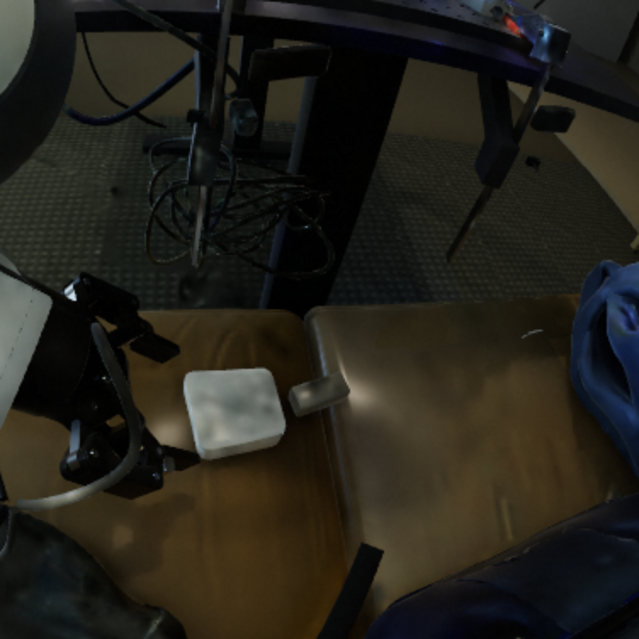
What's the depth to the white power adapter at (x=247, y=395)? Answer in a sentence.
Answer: The range from the camera to the white power adapter at (x=247, y=395) is 38.2 centimeters.
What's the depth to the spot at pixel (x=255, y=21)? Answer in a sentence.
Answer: The range from the camera to the spot at pixel (x=255, y=21) is 26.2 centimeters.
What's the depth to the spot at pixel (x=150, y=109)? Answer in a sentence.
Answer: The range from the camera to the spot at pixel (x=150, y=109) is 144.7 centimeters.
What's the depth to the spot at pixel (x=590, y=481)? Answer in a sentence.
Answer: The range from the camera to the spot at pixel (x=590, y=481) is 41.7 centimeters.
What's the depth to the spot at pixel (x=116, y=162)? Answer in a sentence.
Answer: The range from the camera to the spot at pixel (x=116, y=162) is 123.2 centimeters.
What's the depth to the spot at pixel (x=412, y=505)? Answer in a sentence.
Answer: The range from the camera to the spot at pixel (x=412, y=505) is 39.4 centimeters.
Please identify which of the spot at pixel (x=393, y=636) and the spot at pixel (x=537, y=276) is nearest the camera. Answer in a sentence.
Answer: Looking at the spot at pixel (x=393, y=636) and the spot at pixel (x=537, y=276), the camera sits closer to the spot at pixel (x=393, y=636).
